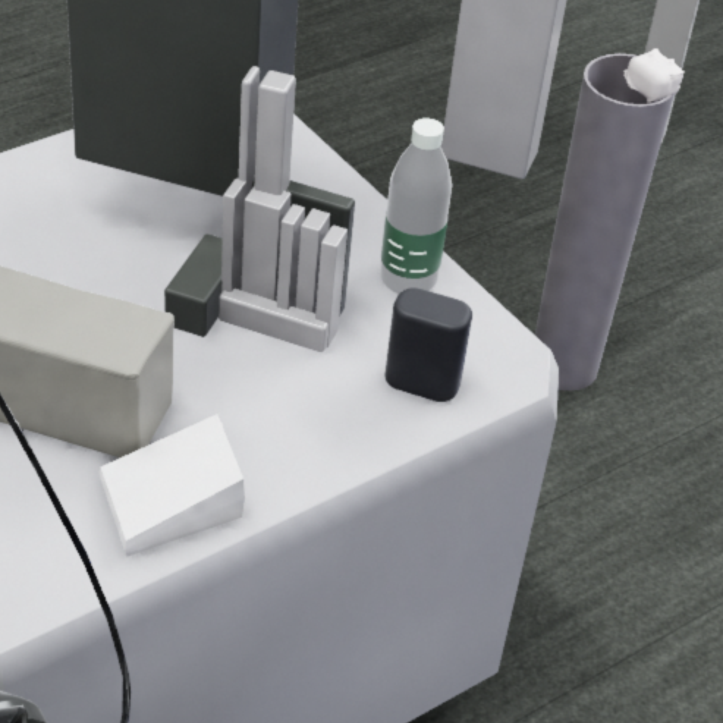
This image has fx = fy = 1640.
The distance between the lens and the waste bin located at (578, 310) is 2.28 metres.
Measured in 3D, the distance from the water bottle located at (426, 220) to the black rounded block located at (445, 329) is 0.15 metres.
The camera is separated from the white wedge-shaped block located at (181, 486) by 1.44 metres.
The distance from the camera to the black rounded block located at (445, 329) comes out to 1.53 metres.
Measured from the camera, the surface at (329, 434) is 1.55 metres away.
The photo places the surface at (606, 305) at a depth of 2.29 metres.
